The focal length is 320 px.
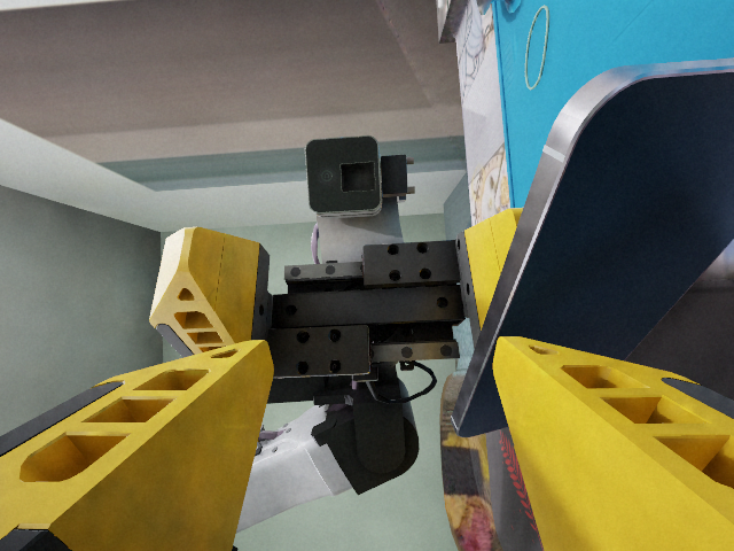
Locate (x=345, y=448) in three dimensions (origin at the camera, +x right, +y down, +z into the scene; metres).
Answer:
(-0.016, 0.129, 0.239)

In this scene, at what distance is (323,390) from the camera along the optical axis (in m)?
0.25

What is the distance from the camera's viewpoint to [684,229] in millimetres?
90

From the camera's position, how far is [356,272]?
0.597 feet

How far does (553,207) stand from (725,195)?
2.13 inches

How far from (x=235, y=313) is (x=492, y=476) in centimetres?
41.5

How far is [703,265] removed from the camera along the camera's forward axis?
0.11 meters

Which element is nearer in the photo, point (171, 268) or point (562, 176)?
point (562, 176)

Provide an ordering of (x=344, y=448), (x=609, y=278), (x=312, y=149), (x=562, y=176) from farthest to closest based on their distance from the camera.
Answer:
(x=344, y=448), (x=312, y=149), (x=609, y=278), (x=562, y=176)

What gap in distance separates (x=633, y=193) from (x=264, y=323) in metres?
0.15

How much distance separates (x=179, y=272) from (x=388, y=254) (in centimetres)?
10.5

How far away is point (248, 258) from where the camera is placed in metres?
0.14

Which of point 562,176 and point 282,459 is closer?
point 562,176

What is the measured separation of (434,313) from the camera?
6.53 inches

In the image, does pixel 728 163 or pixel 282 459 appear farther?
pixel 282 459

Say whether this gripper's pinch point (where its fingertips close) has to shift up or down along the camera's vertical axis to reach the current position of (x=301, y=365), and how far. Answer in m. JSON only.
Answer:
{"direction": "down", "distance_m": 0.022}

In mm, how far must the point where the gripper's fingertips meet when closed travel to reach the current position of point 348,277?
90

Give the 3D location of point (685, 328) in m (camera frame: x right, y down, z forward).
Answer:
(0.134, 0.023, 0.135)

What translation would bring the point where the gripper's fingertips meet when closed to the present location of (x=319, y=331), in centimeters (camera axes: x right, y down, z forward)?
(-2.8, 0.5, 6.6)

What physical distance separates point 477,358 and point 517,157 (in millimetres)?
227

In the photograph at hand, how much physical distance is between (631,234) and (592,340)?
53mm

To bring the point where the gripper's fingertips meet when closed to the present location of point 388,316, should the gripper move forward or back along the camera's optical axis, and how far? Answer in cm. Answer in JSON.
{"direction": "forward", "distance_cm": 7.1}

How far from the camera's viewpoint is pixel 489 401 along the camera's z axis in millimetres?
137

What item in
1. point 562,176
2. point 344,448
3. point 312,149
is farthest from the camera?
point 344,448

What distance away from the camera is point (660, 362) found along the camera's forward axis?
14.8 cm

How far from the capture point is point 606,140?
0.212 feet

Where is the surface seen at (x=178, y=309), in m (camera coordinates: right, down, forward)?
(-0.063, 0.011, 0.107)
